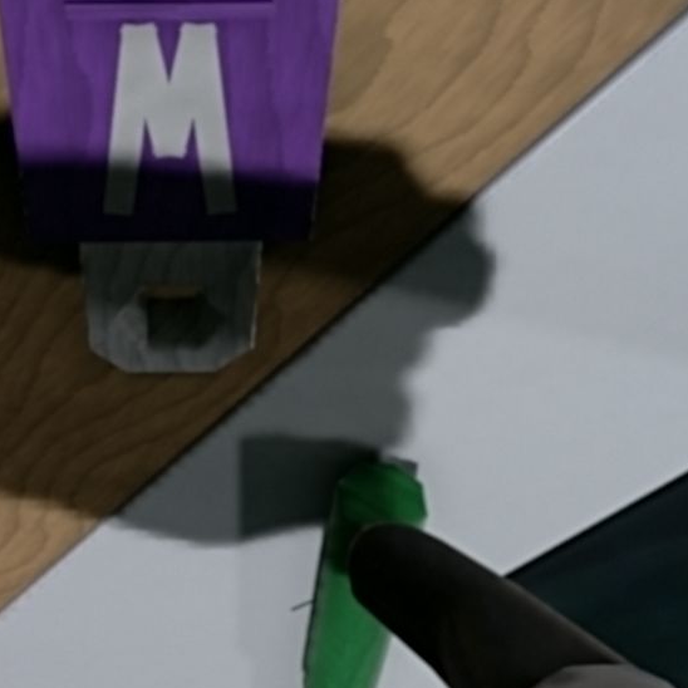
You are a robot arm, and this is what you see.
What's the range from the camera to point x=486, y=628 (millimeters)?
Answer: 112 mm
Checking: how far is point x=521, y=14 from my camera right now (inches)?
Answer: 5.8 in
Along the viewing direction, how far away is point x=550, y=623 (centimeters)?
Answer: 11.2 cm
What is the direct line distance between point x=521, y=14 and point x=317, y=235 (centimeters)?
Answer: 4.1 cm
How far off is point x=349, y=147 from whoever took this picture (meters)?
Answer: 0.159 m
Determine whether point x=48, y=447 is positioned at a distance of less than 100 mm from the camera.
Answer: nope
